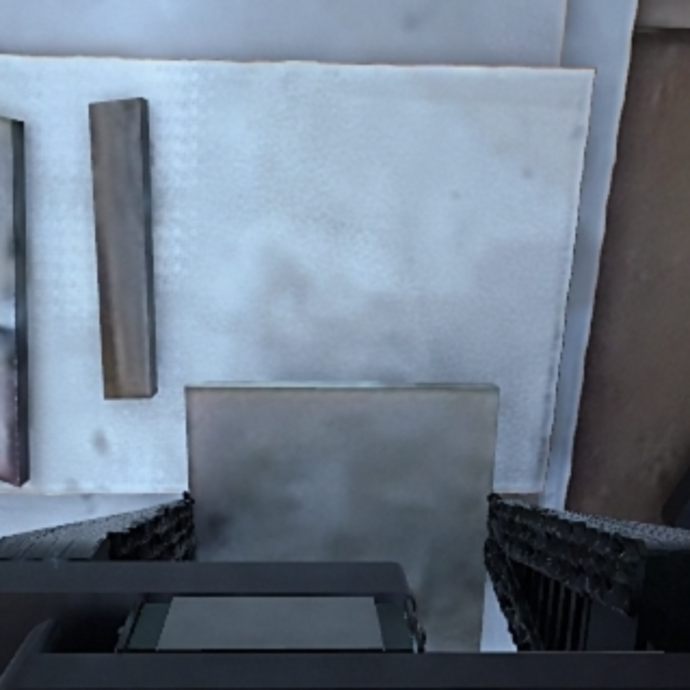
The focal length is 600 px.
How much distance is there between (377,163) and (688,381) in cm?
17.8

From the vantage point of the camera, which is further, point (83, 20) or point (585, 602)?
point (83, 20)

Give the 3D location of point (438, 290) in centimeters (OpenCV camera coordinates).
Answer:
(3.4, -2.0, 22.8)

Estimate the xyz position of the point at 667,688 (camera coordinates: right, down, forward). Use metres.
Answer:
(0.038, 0.041, 0.075)

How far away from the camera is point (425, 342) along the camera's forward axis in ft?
0.762

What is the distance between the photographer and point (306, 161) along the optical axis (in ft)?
0.698

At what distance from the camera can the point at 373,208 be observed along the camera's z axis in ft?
0.717

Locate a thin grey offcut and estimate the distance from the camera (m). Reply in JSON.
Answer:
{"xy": [128, 351], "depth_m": 0.214}

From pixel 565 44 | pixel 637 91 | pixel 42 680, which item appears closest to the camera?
pixel 42 680

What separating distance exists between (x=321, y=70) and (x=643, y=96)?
0.135 m

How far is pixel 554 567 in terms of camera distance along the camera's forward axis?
0.432ft

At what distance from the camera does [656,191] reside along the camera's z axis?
261 mm

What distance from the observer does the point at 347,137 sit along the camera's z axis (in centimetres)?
21.2

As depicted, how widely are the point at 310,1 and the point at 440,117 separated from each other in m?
0.060

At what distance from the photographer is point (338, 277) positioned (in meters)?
0.223

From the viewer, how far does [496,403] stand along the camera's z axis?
16.4 centimetres

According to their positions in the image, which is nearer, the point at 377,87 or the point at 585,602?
the point at 585,602

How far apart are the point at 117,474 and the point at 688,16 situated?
28.1cm
